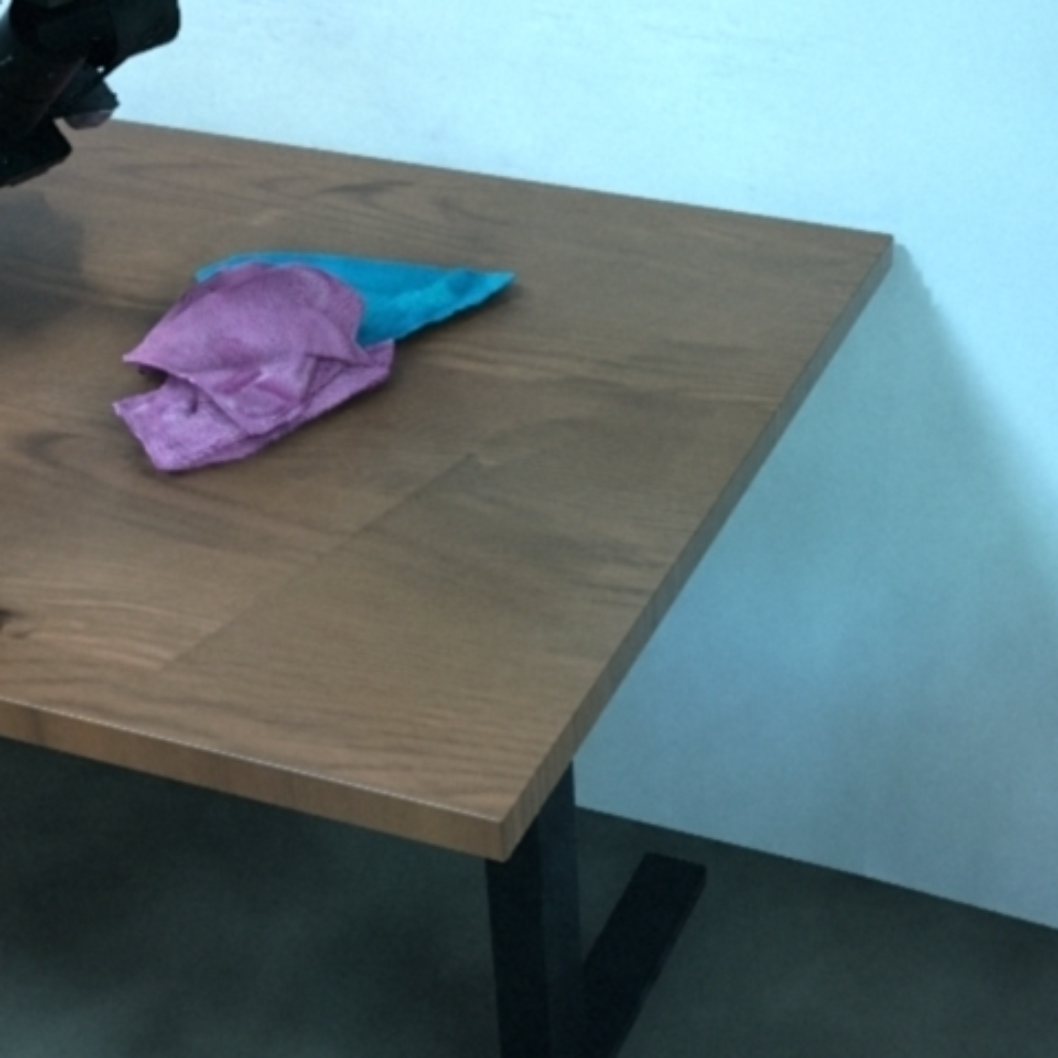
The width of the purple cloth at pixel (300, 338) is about 0.20 m.
